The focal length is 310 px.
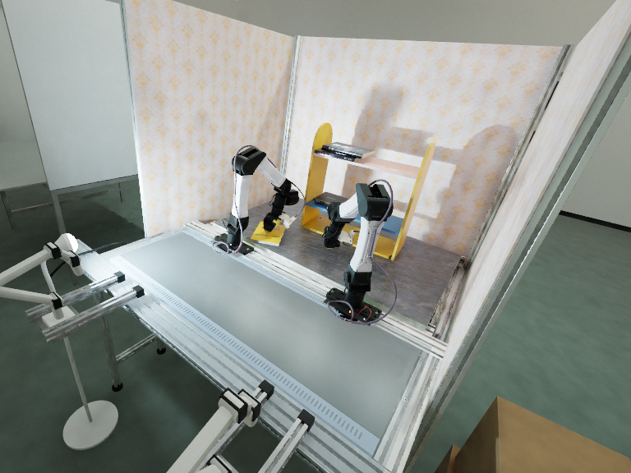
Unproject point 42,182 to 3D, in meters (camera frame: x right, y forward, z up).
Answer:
(-1.670, 1.669, 0.329)

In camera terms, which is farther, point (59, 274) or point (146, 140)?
point (59, 274)

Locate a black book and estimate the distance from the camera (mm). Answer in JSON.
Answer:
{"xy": [331, 145], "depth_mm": 1509}

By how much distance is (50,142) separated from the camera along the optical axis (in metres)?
1.603

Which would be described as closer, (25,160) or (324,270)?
(324,270)

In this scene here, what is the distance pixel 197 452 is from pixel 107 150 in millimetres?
2113

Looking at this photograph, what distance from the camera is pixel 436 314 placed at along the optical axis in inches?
51.09

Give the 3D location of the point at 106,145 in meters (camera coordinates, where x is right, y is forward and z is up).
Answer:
(-1.401, 1.884, 0.607)

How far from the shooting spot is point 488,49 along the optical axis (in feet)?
4.579

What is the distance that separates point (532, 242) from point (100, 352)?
2.009 m

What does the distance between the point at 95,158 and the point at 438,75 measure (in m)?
2.041

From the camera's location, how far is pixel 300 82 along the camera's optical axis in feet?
6.028

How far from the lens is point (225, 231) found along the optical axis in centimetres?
154.1

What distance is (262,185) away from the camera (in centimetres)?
196.7

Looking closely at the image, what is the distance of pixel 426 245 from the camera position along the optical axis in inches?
68.67

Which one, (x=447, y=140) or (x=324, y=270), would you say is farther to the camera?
(x=447, y=140)

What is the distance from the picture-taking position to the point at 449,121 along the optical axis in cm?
154.7

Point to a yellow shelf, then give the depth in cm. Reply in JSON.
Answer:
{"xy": [399, 227], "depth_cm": 153.3}

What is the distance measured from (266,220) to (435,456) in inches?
53.76
